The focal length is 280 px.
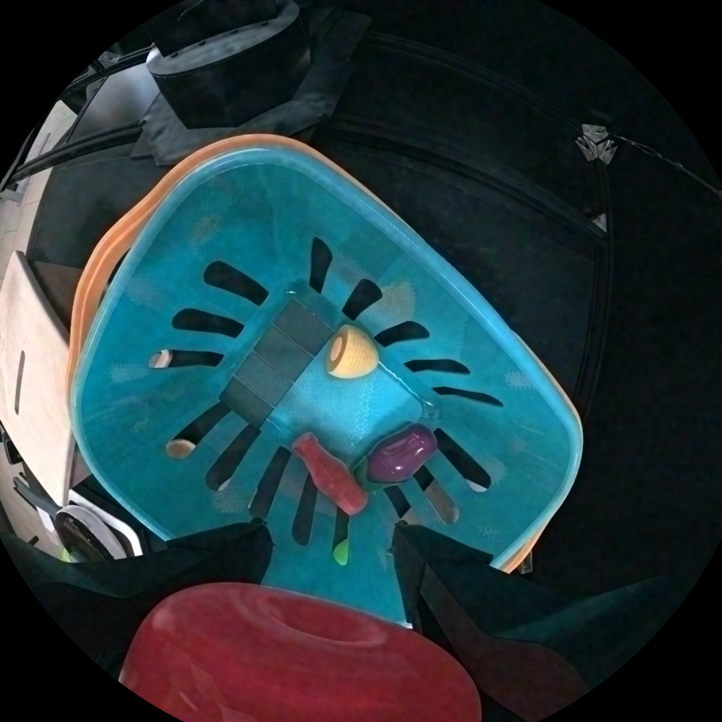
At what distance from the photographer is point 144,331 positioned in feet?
0.34

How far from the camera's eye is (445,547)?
4.8cm

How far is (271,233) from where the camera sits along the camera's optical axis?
133 millimetres

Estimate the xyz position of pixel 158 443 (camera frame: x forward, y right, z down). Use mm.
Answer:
(129, -121, 49)

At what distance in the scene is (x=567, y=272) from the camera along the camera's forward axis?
0.755 feet

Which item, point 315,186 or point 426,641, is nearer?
point 426,641

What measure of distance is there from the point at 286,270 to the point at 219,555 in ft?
0.58

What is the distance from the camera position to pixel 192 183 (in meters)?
0.07

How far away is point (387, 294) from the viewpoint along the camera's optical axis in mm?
130

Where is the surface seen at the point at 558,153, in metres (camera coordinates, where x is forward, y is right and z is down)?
(0.211, 0.245, -0.258)

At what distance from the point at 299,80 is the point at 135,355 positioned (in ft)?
0.82

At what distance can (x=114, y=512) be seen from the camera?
0.640 feet

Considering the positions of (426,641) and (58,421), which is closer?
(426,641)

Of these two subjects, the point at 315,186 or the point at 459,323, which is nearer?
the point at 315,186

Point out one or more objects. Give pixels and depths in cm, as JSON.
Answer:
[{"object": "purple eggplant", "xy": [393, 461], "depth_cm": 19.7}]

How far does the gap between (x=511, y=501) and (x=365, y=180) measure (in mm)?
260

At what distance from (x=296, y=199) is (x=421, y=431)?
6.71 inches

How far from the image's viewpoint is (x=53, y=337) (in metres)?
0.09
